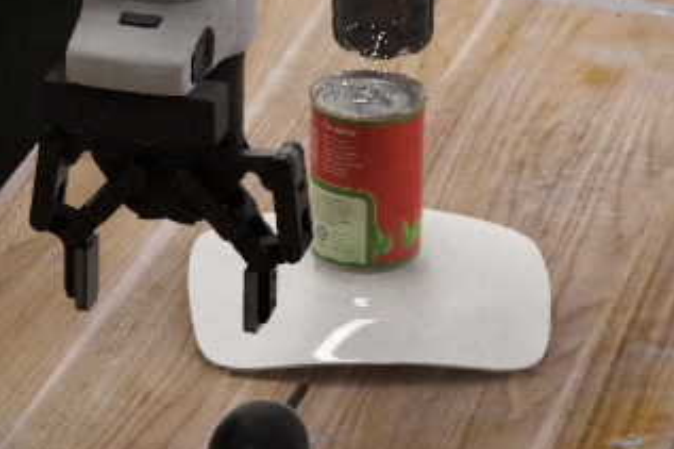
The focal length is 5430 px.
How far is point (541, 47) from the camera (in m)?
3.531
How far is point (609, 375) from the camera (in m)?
3.100
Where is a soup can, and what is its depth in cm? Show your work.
Location: (373, 137)
Edges: (367, 70), (367, 274)
Apparent size = 274 - 70 = 204 px
Actual size ≈ 12.0 cm
Depth = focal length × actual size / apparent size = 5430 × 12.0 / 204 = 319.4 cm
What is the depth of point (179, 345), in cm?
312.1
